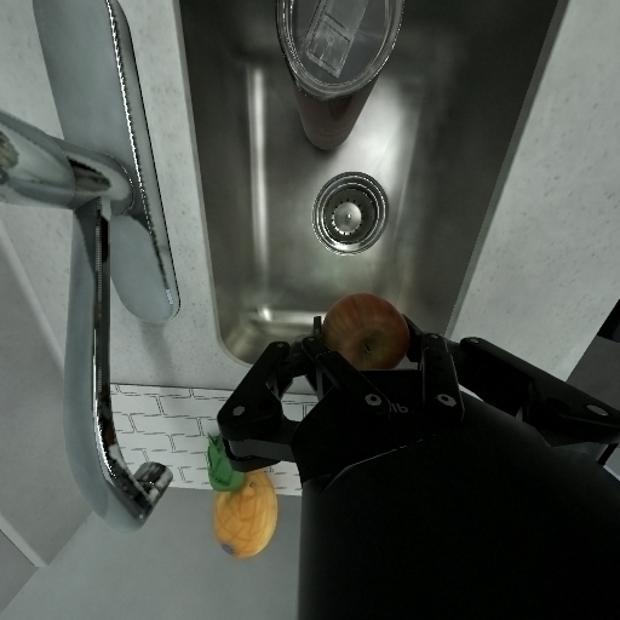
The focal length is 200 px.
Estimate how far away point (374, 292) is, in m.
0.360
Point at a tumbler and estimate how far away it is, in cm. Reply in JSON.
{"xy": [328, 124], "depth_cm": 20.4}
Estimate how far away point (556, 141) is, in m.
0.158
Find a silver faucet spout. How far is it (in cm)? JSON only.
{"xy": [114, 498], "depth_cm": 10.2}
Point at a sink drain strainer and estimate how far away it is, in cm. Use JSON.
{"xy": [355, 210], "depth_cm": 34.1}
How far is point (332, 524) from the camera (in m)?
0.038
